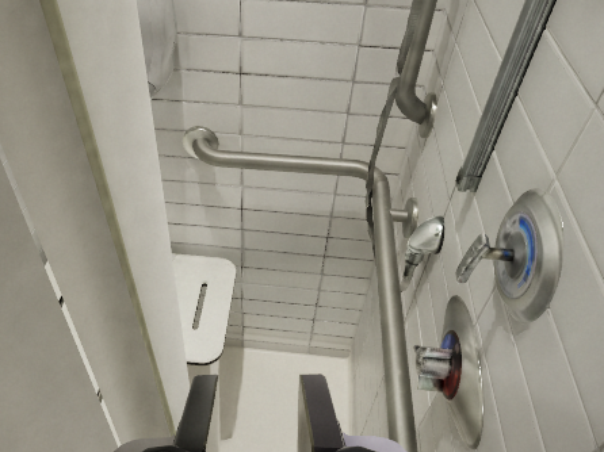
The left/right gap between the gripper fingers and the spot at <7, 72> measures 7.7 centimetres left.
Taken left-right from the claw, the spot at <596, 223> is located 26.7 centimetres right.
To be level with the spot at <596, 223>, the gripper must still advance 27.9 centimetres.
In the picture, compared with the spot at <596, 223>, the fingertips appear lower.
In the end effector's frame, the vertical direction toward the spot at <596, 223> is up.
